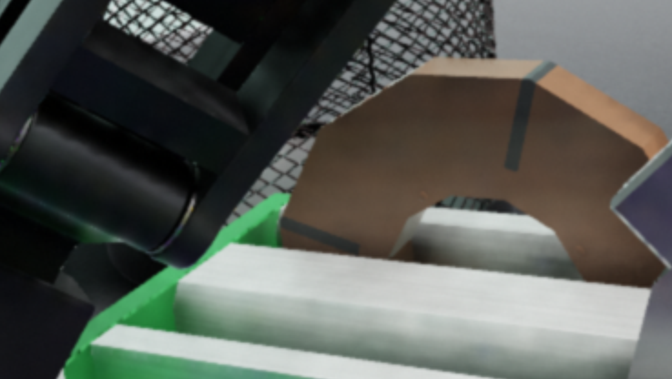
### Is the camera more than 20 centimetres away from the surface at (631, 62)? Return a boolean.
true

### how far is it the surface at (631, 62) to the surface at (328, 319)
[cm] Round it.
25 centimetres

### What's the straight distance from the surface at (221, 10) over to the surface at (439, 81) in cm? Round it.
8 centimetres

